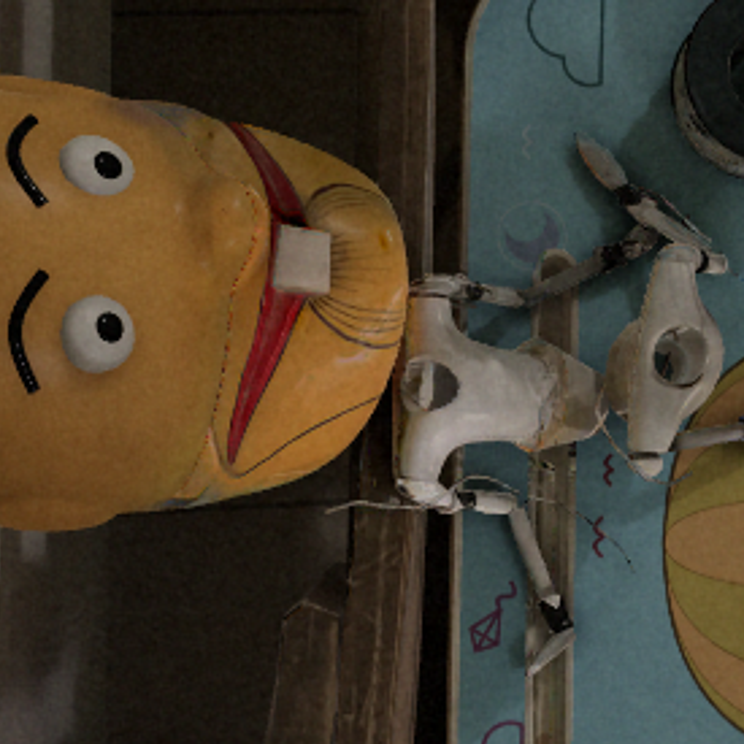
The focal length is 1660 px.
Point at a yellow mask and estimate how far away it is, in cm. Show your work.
Position in the image: (174, 347)
Opposite edges: (158, 100), (158, 511)
Size in pixels = 511 − 100 = 411 px
Physical size ≈ 15.7 cm
Depth = focal length × physical size ÷ size in pixels = 1660 × 15.7 ÷ 411 = 63.4 cm
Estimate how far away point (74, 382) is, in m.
0.568
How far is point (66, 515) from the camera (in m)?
0.602
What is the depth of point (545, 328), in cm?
80.4
